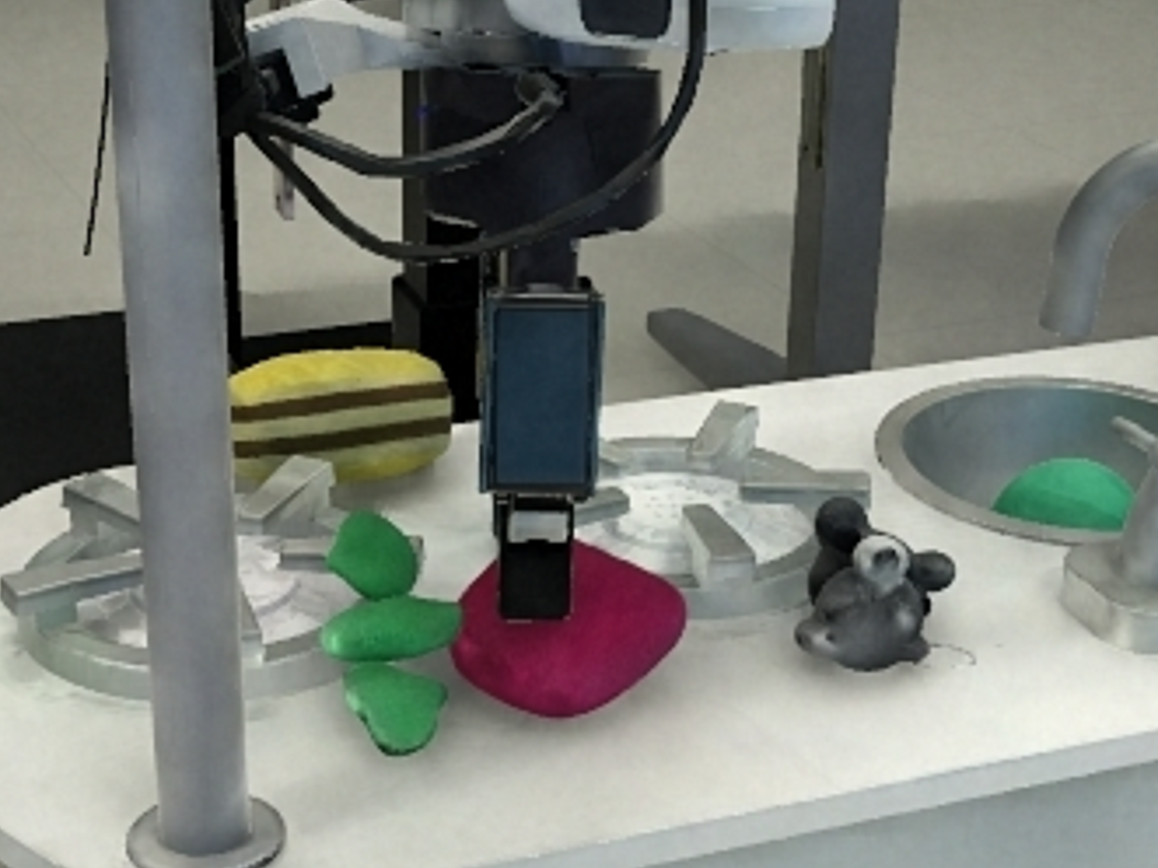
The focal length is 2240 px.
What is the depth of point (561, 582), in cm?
67.0
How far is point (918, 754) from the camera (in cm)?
69.8
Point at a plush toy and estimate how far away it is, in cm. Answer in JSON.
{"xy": [568, 666], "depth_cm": 69.6}
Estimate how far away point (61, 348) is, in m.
1.797
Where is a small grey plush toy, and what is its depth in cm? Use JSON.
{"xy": [865, 568], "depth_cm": 73.7}
